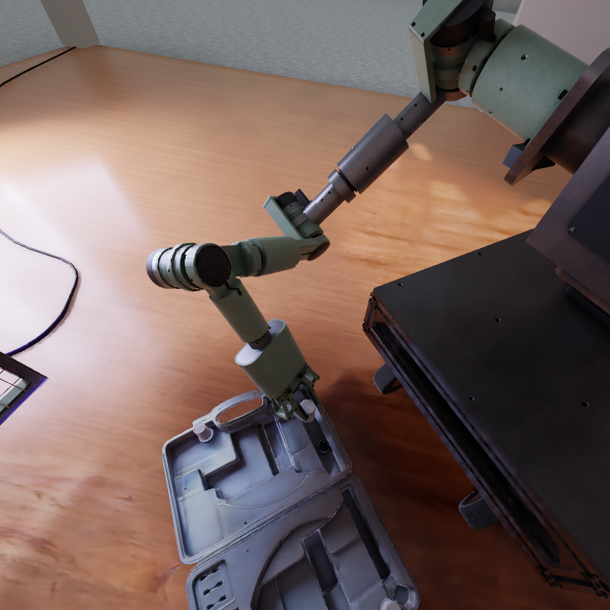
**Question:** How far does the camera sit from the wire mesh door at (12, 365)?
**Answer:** about 64.8cm

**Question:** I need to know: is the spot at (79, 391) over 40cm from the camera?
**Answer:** yes

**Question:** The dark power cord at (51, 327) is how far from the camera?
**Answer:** about 97.5cm

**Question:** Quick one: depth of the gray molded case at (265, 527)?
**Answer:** about 54.8cm

